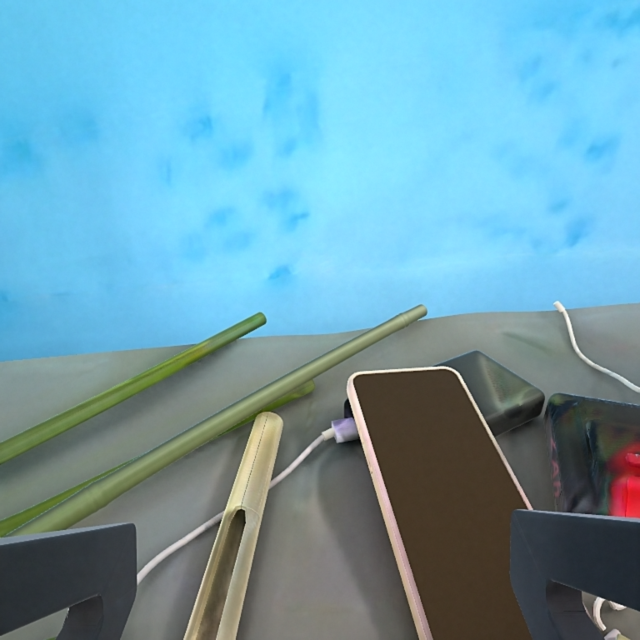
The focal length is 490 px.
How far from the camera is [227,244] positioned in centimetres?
90.5

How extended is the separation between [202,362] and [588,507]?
0.29 metres

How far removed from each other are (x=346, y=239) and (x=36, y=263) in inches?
21.83

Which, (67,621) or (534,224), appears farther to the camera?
(534,224)

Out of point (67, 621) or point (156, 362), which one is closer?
point (67, 621)

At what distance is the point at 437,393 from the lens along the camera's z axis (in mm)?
323

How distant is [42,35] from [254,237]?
1.400 ft

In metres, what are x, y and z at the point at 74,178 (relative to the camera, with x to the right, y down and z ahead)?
(-0.401, -0.231, 0.807)

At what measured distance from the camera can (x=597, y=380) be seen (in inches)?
15.72

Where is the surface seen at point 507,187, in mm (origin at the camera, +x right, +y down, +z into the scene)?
(356, -253, 941)

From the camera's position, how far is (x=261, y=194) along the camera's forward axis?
87.1 centimetres

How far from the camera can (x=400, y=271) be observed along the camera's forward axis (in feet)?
3.25

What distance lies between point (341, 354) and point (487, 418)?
116mm

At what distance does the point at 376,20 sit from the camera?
0.77 m

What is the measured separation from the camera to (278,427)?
0.33m

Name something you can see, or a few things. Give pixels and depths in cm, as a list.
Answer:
- thin green bamboo stick (250, 402): 32.9 cm
- white charging cable (345, 428): 32.9 cm

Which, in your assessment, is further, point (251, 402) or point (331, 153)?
point (331, 153)

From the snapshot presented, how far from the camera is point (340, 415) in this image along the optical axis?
1.200 feet
